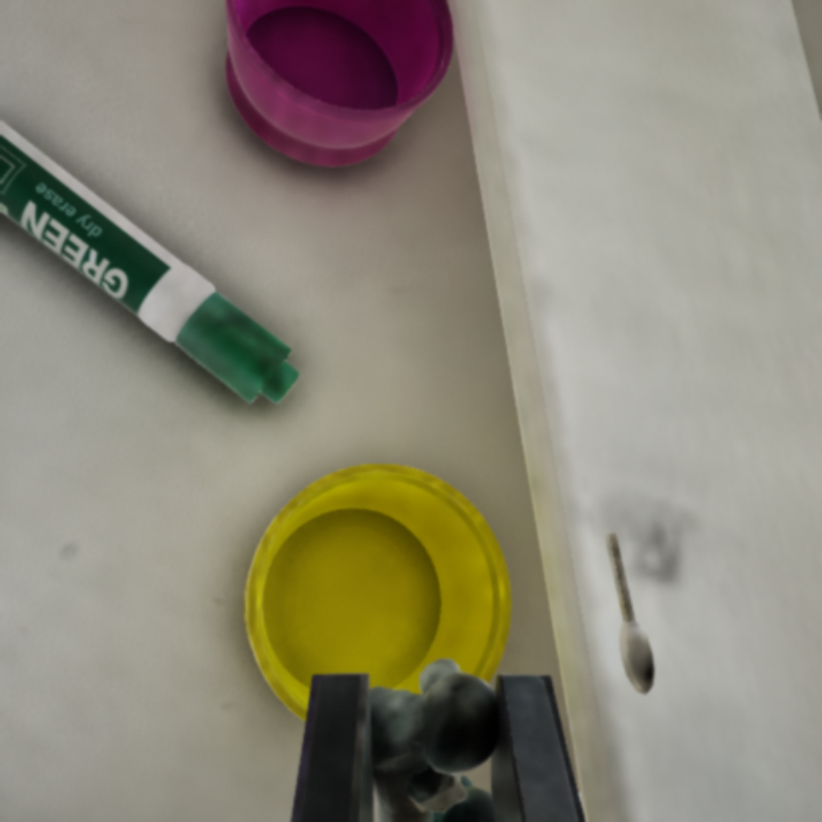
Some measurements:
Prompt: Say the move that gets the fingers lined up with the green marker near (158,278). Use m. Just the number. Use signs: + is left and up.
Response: [0.064, 0.037]

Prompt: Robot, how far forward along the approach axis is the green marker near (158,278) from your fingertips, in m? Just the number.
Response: 0.103

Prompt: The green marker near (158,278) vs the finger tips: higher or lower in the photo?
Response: higher

